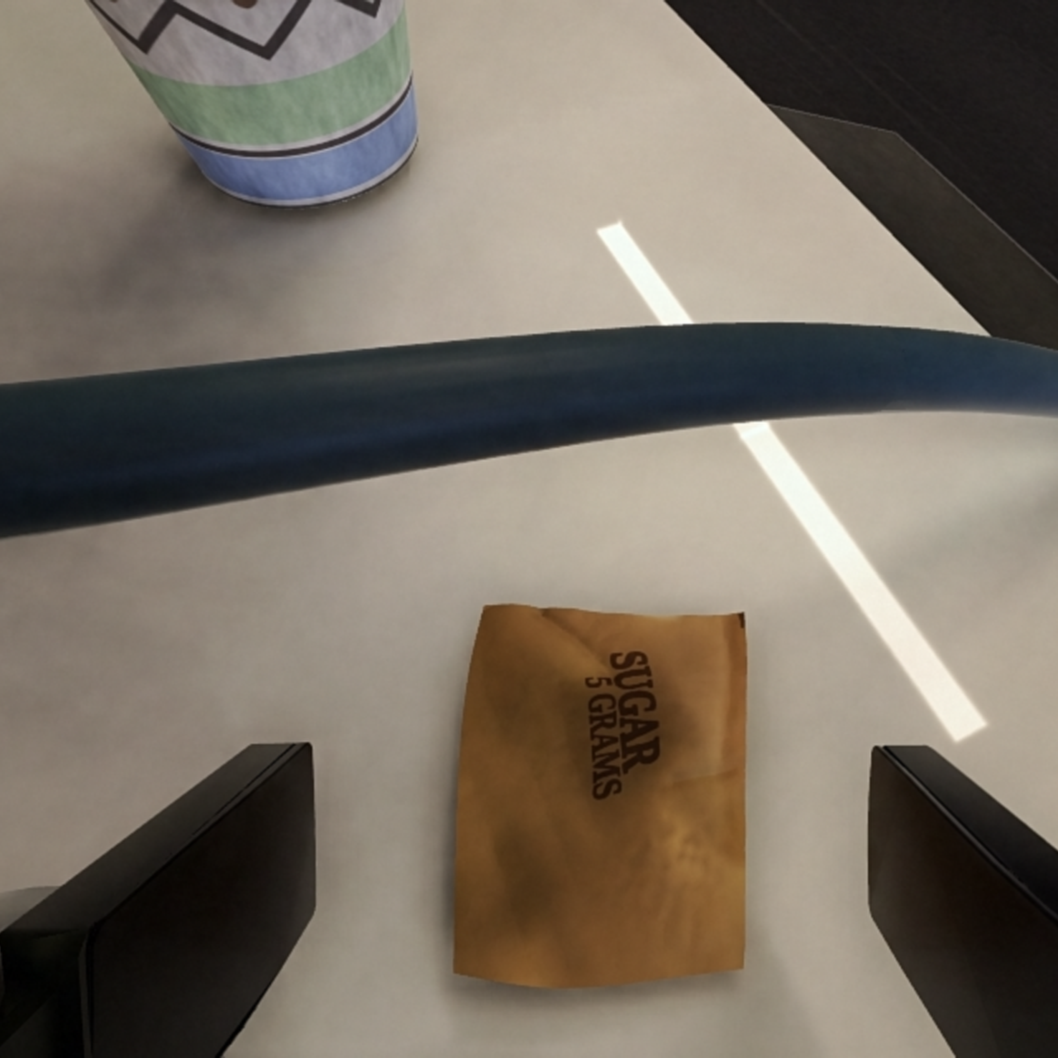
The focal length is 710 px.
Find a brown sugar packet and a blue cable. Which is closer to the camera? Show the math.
Brown sugar packet: at (544, 814), depth ~ 10.8 cm
Blue cable: at (65, 438), depth ~ 3.8 cm
Depths: 3.8 < 10.8
Closer: blue cable
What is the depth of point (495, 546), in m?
0.137
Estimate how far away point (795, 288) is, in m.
0.172
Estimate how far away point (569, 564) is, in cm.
13.5
